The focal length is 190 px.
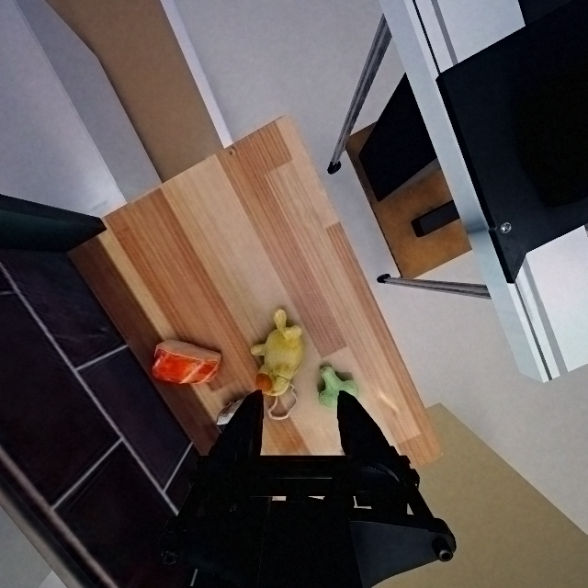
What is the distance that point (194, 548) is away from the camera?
0.207 ft

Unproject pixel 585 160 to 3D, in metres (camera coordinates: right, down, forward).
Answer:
(0.200, -0.092, 0.127)

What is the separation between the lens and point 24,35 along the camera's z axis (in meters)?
0.167

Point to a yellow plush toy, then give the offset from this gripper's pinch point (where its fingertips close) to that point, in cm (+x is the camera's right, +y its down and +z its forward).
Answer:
[287,356], offset (-1.0, -2.4, 3.0)

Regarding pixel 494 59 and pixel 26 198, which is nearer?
pixel 494 59

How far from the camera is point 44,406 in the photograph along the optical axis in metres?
0.121

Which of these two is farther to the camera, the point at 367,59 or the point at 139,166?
the point at 367,59

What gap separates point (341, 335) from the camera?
19.1 cm

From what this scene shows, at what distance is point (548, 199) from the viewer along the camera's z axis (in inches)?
6.24

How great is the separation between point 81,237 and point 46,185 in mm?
79

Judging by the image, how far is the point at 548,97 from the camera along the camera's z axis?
0.132 m

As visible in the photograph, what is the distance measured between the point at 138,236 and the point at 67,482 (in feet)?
0.598

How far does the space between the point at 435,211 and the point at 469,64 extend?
0.524m

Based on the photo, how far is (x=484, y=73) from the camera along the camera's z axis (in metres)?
0.146

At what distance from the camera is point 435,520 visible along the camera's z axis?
0.065 meters

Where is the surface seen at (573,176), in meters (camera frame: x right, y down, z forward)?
(0.203, -0.085, 0.135)

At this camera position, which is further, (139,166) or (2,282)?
(139,166)

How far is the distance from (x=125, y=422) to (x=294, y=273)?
0.638 ft
